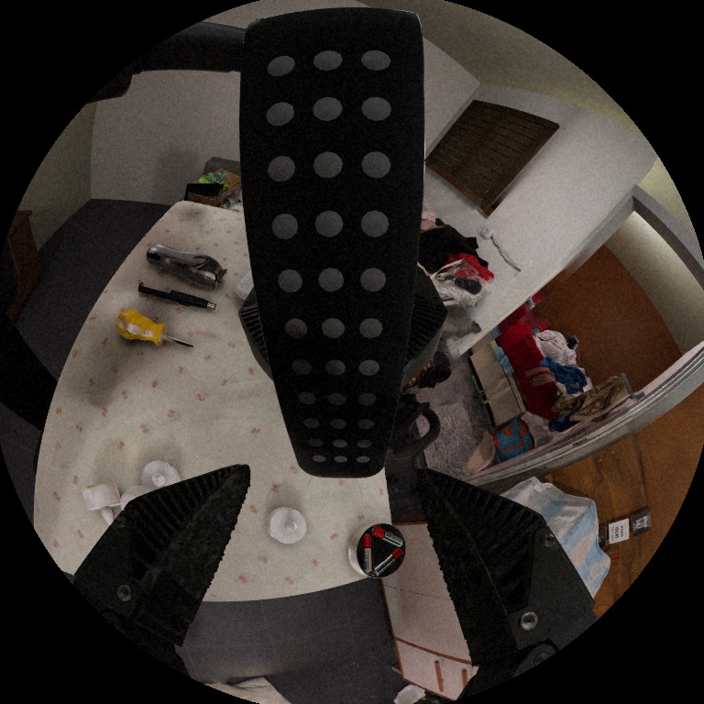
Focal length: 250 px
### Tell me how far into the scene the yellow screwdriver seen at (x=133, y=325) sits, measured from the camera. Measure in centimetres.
About 20 cm.

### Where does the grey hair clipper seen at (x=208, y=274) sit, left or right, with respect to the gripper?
Left.

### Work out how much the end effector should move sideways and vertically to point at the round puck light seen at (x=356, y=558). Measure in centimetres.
Right 1 cm and down 18 cm.

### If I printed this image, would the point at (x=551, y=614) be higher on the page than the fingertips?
No.

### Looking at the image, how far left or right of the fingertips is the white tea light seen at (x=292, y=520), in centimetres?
Left 5 cm.

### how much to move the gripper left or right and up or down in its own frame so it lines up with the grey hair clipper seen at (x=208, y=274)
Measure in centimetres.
Left 18 cm and up 10 cm.

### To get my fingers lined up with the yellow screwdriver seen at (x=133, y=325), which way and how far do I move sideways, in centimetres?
Left 23 cm.

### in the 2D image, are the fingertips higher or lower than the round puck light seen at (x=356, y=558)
Higher.

